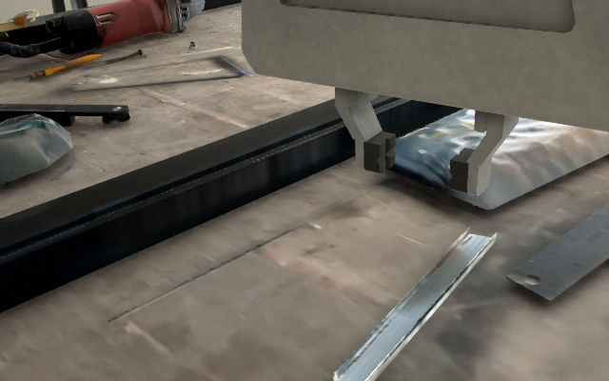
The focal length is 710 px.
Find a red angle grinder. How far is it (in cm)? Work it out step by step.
Pixel: (84, 33)
Edge pixels: (98, 5), (106, 47)
Span in the image = sqrt((106 - 98)^2 + (47 - 5)^2) = 43 px
Physical span: about 5.5 cm
Distance = focal length * physical span / span in the image = 710 * 5.5 / 43 = 90.8 cm
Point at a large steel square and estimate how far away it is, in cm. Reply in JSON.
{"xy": [560, 257], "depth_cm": 42.9}
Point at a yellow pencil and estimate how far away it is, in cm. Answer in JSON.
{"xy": [68, 64], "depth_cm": 88.5}
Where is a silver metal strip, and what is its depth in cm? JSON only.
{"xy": [376, 353], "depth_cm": 36.3}
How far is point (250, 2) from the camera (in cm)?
36.5
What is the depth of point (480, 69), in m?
0.31
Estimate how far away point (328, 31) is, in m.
0.34
